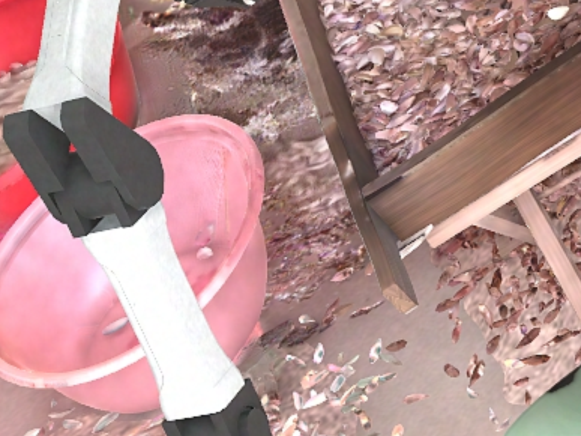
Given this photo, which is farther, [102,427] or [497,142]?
[102,427]

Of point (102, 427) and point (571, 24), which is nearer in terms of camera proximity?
point (571, 24)

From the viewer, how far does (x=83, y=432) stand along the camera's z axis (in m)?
3.96

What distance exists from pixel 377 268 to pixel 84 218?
26.4 centimetres

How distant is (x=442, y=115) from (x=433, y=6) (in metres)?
0.17

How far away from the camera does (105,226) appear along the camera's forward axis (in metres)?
3.25

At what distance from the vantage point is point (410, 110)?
346.4cm

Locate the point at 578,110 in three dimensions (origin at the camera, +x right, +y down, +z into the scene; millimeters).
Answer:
(262, -98, 3338)

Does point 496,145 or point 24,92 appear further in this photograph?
point 24,92

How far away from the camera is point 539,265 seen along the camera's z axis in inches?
146.24

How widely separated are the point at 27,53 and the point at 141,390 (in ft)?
2.32

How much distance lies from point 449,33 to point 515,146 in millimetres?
209

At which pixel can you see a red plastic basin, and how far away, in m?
(14, 38), 4.435 m

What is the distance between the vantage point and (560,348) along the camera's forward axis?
3.64 meters

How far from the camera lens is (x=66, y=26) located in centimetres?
322.5

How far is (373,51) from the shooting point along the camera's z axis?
3.54 meters

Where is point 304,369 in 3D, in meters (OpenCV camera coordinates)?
(0.014, 0.157, 3.833)

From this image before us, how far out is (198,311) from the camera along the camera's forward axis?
10.809ft
